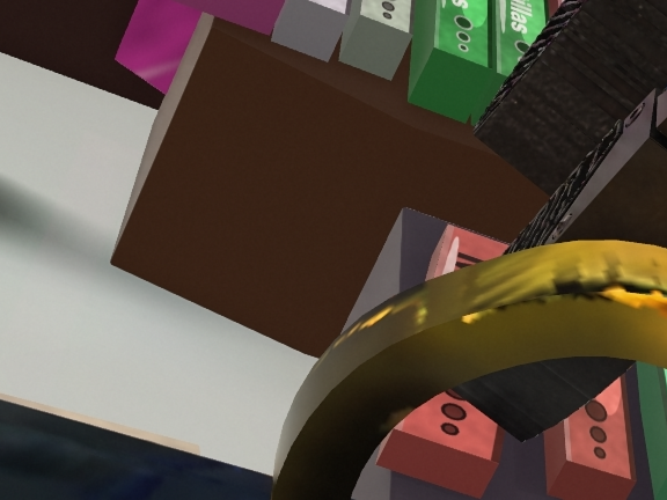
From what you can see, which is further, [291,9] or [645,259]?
[291,9]

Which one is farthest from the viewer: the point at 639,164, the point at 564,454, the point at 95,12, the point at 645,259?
the point at 95,12

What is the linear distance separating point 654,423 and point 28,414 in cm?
18.3

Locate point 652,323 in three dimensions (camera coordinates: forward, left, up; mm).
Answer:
(439, -50, -12)

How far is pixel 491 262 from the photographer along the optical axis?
17.72 inches

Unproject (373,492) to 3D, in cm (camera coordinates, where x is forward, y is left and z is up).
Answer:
(55.5, -0.8, -4.8)

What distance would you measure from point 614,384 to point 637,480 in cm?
2.3

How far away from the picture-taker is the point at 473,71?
2.238 feet

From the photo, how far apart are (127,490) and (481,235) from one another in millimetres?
205

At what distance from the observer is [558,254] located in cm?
44.7

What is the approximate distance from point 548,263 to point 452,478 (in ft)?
0.364

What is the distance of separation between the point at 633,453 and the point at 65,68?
0.264 m

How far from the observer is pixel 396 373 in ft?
1.454

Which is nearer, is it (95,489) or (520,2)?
(95,489)

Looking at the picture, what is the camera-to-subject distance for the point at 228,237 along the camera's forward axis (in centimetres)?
70.0

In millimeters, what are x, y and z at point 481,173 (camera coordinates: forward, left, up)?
(685, -36, 19)

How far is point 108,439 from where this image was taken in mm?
456

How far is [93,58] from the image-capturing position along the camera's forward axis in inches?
31.15

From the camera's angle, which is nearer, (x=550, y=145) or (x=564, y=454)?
(x=564, y=454)

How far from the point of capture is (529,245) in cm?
50.1

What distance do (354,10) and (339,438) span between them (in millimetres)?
265

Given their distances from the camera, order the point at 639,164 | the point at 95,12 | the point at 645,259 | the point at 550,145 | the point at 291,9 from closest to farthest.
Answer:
the point at 645,259, the point at 639,164, the point at 550,145, the point at 291,9, the point at 95,12

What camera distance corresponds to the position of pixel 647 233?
481mm
